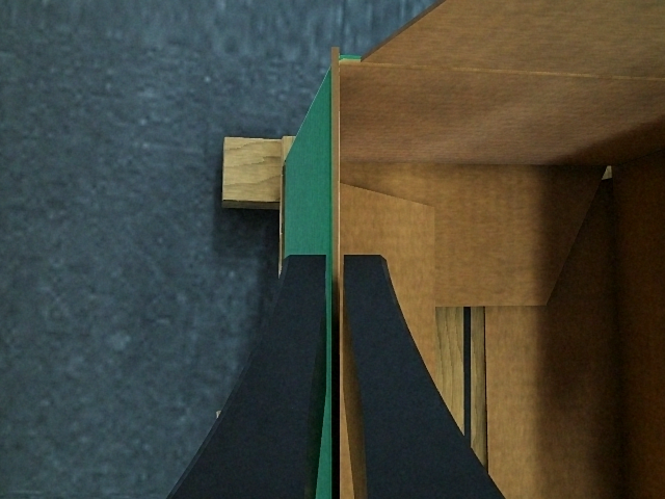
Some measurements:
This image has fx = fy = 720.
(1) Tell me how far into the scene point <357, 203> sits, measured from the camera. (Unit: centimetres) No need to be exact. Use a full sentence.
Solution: The camera is separated from point <357, 203> by 29 centimetres.
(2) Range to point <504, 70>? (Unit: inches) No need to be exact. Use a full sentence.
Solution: Point <504, 70> sits 7 inches from the camera.
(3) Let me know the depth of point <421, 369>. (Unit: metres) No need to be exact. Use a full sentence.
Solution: Point <421, 369> has a depth from the camera of 0.09 metres.
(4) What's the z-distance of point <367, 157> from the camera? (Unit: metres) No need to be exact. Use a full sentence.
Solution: Point <367, 157> appears at a camera distance of 0.28 metres.
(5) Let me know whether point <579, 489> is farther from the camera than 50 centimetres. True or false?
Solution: False
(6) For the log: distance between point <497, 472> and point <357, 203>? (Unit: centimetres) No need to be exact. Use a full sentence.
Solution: From point <497, 472> to point <357, 203> it is 12 centimetres.
